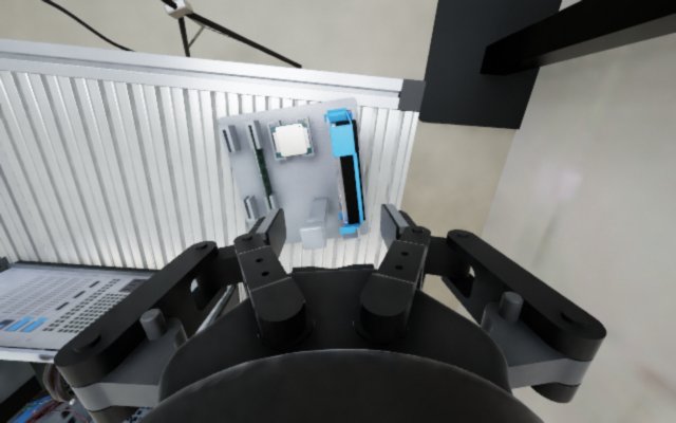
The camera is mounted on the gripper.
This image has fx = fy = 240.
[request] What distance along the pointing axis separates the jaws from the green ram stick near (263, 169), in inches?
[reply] ~8.7 in.
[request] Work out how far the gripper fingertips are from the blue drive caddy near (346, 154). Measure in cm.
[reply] ~8.8 cm.
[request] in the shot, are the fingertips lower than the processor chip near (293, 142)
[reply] Yes.
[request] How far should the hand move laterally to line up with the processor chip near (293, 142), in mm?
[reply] 57 mm left.
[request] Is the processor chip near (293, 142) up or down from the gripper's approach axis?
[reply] Up.
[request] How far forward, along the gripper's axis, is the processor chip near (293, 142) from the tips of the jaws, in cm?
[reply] ~22.0 cm.
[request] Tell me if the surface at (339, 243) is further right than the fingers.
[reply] Yes.
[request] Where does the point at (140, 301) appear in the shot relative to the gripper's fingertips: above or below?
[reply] Below.
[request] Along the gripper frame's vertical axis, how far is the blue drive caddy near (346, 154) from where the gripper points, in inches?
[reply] 1.2 in up.
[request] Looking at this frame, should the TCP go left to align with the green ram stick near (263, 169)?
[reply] Yes.
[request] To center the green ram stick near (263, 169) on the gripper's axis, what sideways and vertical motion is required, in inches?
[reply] 4.1 in left / 0.5 in down.
